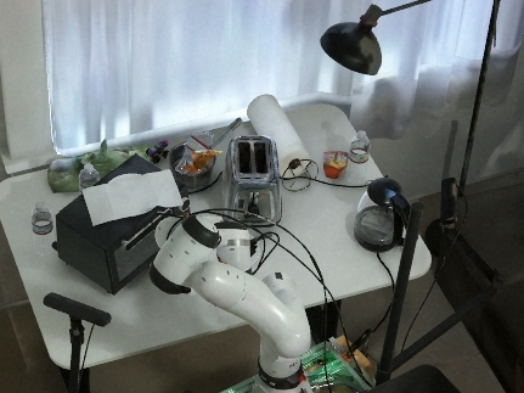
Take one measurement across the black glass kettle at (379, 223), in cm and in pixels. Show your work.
Actual size: about 22.8 cm
Edge pixels: (374, 250), (389, 177)
Size in pixels = sqrt((389 - 374)^2 + (250 - 177)^2) = 75 px
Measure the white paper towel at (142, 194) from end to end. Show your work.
Actual size: about 27.4 cm
Edge pixels: (87, 207), (177, 186)
Size in pixels = sqrt((177 - 87)^2 + (207 - 186)^2) = 92 px
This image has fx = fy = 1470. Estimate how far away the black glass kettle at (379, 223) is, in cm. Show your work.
Depth = focal length * actual size / size in pixels = 1470 * 22.8 / 75 = 446.9 cm
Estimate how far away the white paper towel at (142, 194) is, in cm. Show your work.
Depth = focal length * actual size / size in pixels = 1470 * 27.4 / 92 = 437.8 cm
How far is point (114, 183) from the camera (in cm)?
439.3
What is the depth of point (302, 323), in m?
3.774
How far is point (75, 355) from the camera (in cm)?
362.8
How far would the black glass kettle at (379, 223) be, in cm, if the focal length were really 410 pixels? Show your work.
Depth = focal length * actual size / size in pixels = 410 * 22.8 / 75 = 124.6 cm
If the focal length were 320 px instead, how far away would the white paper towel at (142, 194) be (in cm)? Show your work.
Depth = focal length * actual size / size in pixels = 320 * 27.4 / 92 = 95.3 cm
